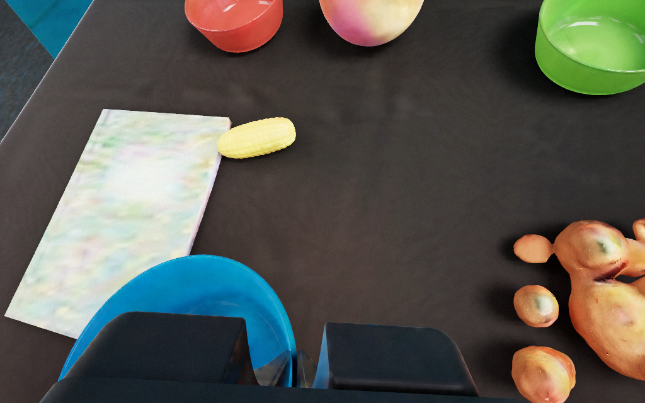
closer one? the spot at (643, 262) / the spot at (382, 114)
The nearer to the camera, of the spot at (643, 262) and the spot at (382, 114), is the spot at (643, 262).
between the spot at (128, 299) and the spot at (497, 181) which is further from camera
Comparing the spot at (497, 181) and the spot at (128, 299), the more distant object is the spot at (497, 181).
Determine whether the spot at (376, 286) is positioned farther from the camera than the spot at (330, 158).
no
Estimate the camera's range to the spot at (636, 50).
From the viewpoint of this photo, the spot at (636, 50) is 12 inches away.
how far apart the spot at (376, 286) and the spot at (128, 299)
Between the spot at (376, 286) and the spot at (128, 299), the distance is 7 inches.
